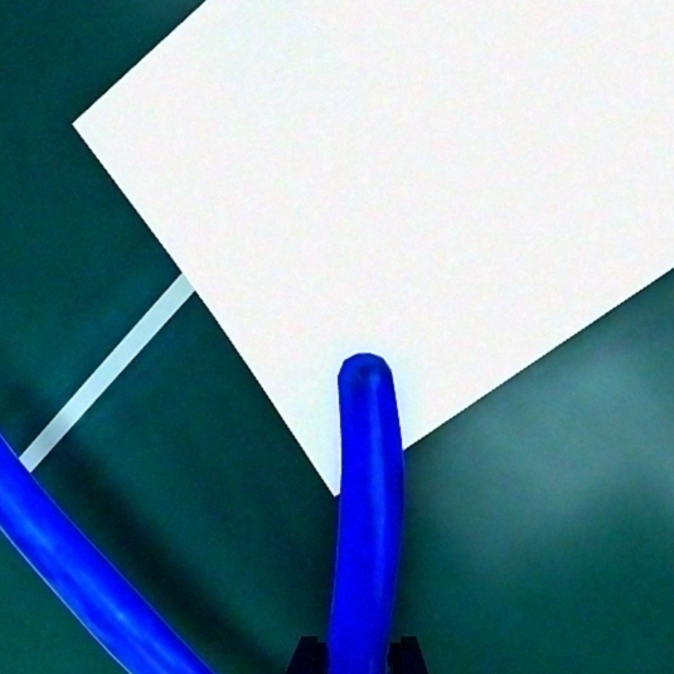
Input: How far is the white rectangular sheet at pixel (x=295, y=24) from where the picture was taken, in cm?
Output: 12.5cm
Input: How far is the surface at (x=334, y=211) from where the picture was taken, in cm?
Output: 13.6cm
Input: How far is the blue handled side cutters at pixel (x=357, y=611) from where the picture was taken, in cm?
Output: 13.9cm
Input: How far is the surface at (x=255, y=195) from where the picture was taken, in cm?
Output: 13.7cm
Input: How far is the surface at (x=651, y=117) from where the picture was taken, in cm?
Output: 12.2cm
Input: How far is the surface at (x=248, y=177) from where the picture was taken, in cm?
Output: 13.6cm
